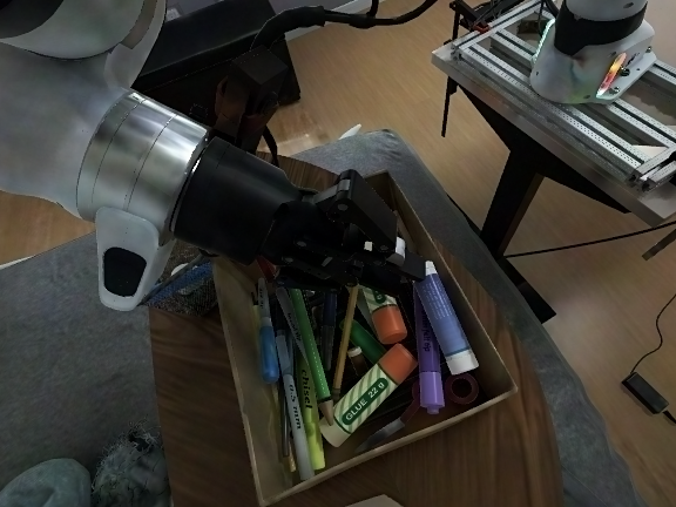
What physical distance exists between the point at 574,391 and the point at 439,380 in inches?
27.43

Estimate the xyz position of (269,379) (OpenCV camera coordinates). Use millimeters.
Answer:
(-63, 115, 316)

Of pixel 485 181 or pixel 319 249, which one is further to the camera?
pixel 485 181

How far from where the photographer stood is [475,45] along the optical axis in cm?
78.4

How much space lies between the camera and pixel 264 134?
0.325 metres

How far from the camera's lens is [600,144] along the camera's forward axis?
607mm

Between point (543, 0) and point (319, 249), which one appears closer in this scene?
point (319, 249)

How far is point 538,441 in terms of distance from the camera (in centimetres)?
31.4

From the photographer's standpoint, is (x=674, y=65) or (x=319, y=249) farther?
(x=674, y=65)

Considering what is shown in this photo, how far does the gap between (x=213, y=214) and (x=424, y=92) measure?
6.368ft

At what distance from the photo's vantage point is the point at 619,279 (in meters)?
1.259

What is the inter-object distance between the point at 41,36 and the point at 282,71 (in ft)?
0.445

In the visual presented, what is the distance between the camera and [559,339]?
1198 mm

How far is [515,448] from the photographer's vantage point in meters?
0.316

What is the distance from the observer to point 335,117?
1.887 metres

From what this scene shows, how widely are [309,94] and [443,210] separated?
135.1cm

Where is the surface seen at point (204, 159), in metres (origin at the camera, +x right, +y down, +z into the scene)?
(-0.080, -0.057, 0.207)
